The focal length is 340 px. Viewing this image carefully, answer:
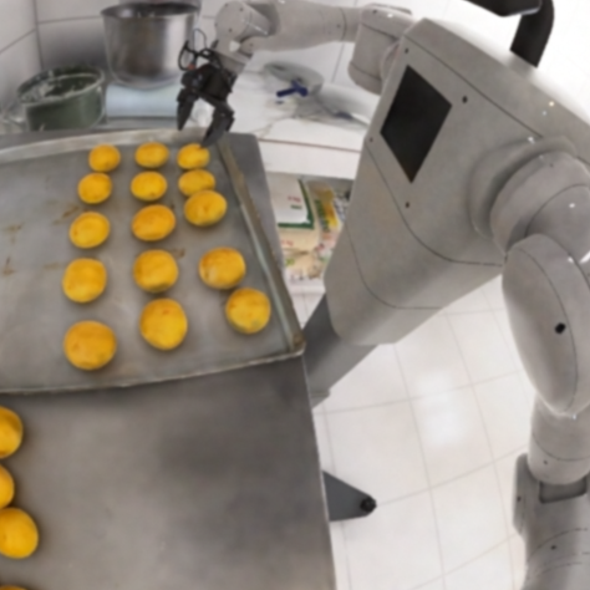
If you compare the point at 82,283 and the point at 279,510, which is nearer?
the point at 279,510

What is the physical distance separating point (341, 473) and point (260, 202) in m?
1.133

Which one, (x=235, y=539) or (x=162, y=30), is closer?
(x=235, y=539)

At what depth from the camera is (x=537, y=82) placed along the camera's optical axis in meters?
0.169

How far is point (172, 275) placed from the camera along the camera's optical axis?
0.489 meters

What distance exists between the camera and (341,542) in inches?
44.03

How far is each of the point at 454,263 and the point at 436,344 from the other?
1.642 meters

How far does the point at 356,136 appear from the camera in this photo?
117.5cm

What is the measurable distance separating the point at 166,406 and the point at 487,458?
5.631 feet

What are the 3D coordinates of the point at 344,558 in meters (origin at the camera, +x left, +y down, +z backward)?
(-0.237, 1.031, -1.081)

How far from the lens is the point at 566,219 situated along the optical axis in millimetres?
164

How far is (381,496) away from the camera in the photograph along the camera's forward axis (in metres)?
1.262

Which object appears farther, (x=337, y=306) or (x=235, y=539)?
(x=337, y=306)

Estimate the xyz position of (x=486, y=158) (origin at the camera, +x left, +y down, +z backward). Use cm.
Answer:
(-14.1, -9.1, -20.9)

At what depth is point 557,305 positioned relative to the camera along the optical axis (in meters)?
0.143

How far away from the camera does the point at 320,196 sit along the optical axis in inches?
69.45

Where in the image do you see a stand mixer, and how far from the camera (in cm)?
(137,24), 62.9 cm

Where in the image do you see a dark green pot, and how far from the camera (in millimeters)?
(84, 102), 745 millimeters

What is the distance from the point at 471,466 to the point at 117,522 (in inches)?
64.92
